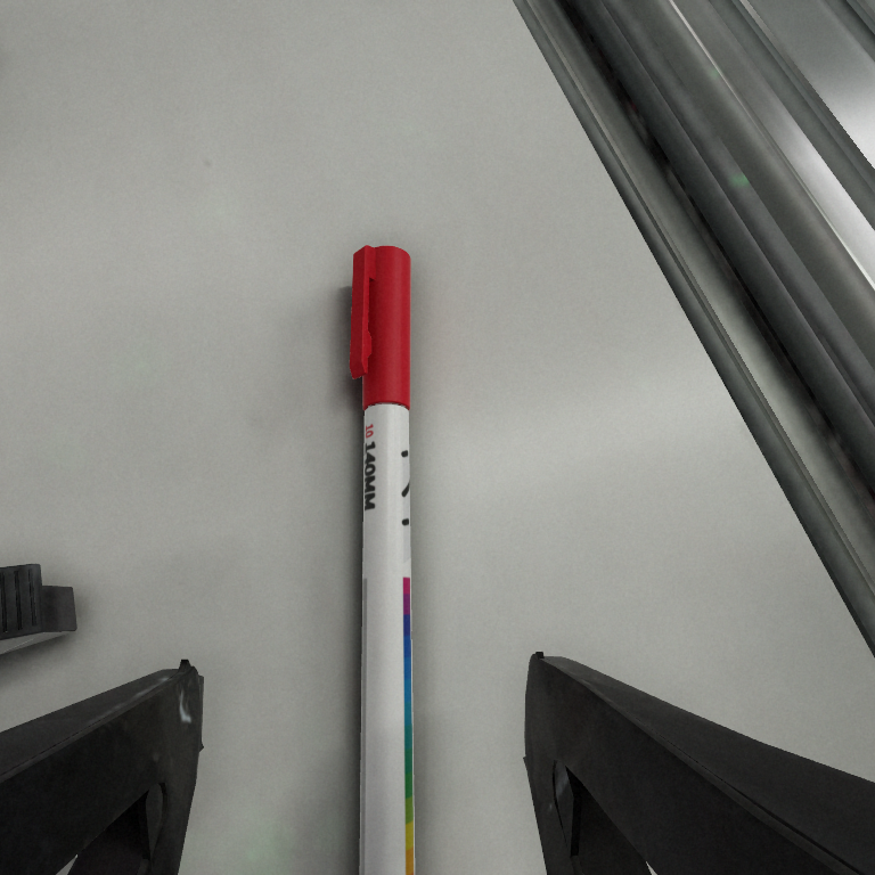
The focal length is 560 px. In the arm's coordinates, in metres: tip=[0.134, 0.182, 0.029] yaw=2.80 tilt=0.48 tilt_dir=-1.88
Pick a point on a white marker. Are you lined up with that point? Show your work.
White marker: pixel (386, 834)
Going straight down, the gripper lands at: (368, 682)
Error right in the picture ~ 0.005 m
Error up in the picture ~ -0.025 m
Picture right, in the arm's axes = (cos(yaw), sin(yaw)) = (cos(2.80), sin(2.80)) = (-0.942, 0.335)
Picture up, in the arm's axes = (-sin(yaw), cos(yaw)) = (-0.335, -0.942)
Move = error right * picture right + error up * picture up = 0.005 * (-0.942, 0.335) + (-0.025) * (-0.335, -0.942) = (0.004, 0.025) m
Target = tip + move = (0.134, 0.182) + (0.004, 0.025) = (0.138, 0.207) m
Length of the move = sqrt(0.004**2 + 0.025**2) = 0.025 m
Lined up (within 0.02 m)? 0.025 >= 0.02, so no
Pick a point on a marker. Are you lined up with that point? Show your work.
Marker: pixel (389, 378)
Going straight down, the gripper lands at: (368, 682)
Error right in the picture ~ 0.004 m
Error up in the picture ~ 0.062 m
Picture right, in the arm's axes = (cos(yaw), sin(yaw)) = (cos(2.80), sin(2.80)) = (-0.942, 0.335)
Picture up, in the arm's axes = (-sin(yaw), cos(yaw)) = (-0.335, -0.942)
Move = error right * picture right + error up * picture up = 0.004 * (-0.942, 0.335) + 0.062 * (-0.335, -0.942) = (-0.025, -0.057) m
Target = tip + move = (0.134, 0.182) + (-0.025, -0.057) = (0.109, 0.125) m
Length of the move = sqrt((-0.025)**2 + (-0.057)**2) = 0.062 m
Lined up (within 0.02 m)? 0.062 >= 0.02, so no
